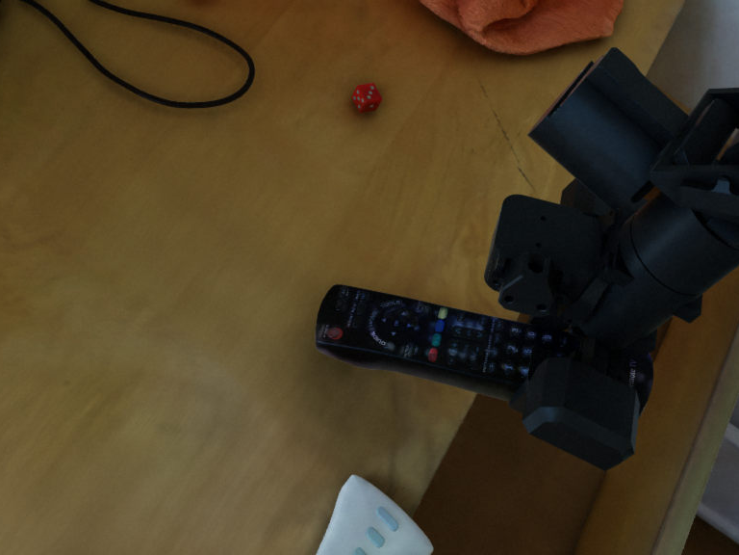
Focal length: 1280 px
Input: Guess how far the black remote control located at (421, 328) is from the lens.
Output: The depth is 802 millimetres.
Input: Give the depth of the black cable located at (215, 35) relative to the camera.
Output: The depth is 918 millimetres.
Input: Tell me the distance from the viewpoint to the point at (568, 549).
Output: Looks like 1084 millimetres.
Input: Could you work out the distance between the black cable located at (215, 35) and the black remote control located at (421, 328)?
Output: About 274 millimetres apart.
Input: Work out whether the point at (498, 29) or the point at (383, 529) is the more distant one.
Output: The point at (498, 29) is more distant.
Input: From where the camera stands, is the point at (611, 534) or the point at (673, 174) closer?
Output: The point at (673, 174) sits closer.
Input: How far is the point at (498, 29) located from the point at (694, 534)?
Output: 1020 millimetres
